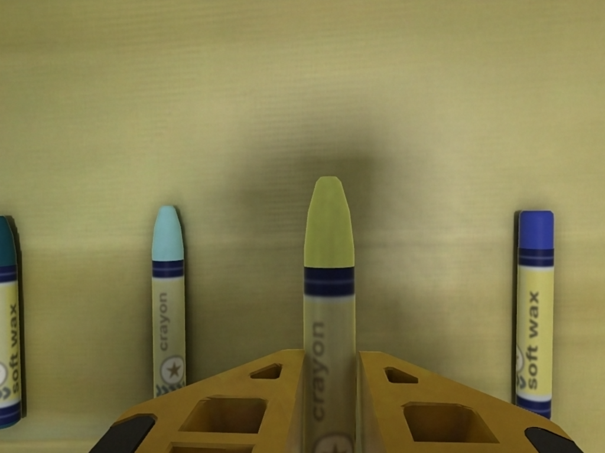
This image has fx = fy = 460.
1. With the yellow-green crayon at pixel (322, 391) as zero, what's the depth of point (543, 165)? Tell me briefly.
Point (543, 165) sits 6.3 centimetres further back.
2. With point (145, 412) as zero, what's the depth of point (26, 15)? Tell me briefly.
Point (26, 15) sits 8.9 centimetres further back.
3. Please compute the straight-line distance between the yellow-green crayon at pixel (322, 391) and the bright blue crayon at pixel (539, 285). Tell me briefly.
Around 8.9 centimetres, point to point.
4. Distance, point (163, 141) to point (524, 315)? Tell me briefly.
Around 13.2 centimetres.
